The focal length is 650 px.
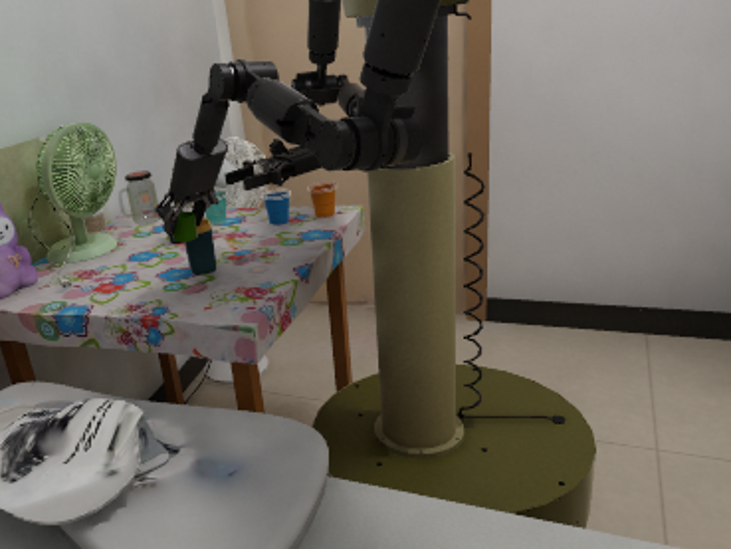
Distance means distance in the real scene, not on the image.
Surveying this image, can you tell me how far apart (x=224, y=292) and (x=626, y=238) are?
66.03 inches

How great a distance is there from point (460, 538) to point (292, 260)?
0.701 metres

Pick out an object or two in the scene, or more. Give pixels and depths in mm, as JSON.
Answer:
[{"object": "light green desk fan", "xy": [86, 181], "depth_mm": 1438}]

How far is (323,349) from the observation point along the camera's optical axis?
2579mm

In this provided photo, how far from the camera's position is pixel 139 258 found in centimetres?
151.6

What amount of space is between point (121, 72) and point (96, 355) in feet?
2.846

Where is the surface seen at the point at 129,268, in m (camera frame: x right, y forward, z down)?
(-0.559, 1.456, -0.013)

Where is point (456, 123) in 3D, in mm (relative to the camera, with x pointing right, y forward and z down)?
(297, 2523, -540)

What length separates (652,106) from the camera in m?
2.322

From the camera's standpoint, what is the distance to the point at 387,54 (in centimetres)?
82.0

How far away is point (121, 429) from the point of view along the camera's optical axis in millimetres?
1041

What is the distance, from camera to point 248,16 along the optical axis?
8.450 ft

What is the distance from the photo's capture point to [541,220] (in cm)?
254.9

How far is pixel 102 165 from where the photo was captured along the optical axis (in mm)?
1478

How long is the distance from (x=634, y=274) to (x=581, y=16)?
0.891 metres
